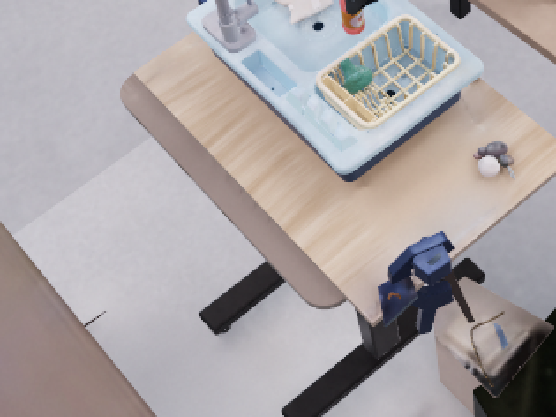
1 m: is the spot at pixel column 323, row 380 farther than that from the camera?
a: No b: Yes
b

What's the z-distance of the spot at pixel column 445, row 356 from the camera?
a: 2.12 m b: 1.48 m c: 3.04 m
a

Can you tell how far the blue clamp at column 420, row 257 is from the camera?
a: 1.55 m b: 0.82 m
a

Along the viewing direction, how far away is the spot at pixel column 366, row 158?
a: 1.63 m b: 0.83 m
a

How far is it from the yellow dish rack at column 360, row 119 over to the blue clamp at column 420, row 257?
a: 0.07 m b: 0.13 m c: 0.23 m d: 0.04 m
c

